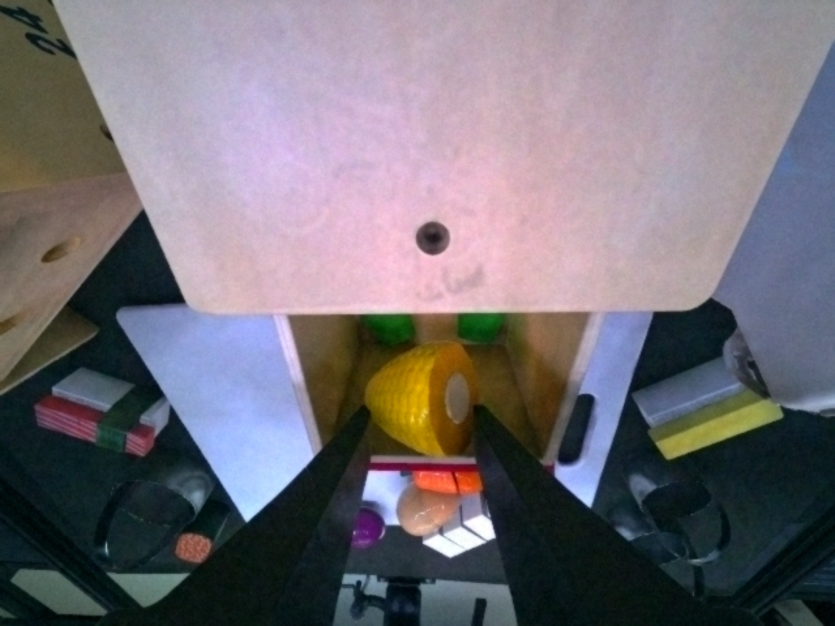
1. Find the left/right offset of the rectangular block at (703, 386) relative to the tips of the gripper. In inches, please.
7.6 inches right, roughly.
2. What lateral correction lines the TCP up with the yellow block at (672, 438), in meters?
Roughly 0.171 meters right.
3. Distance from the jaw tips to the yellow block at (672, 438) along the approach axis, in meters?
The yellow block at (672, 438) is 0.059 meters ahead.
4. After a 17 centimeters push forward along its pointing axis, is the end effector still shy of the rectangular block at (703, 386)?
No
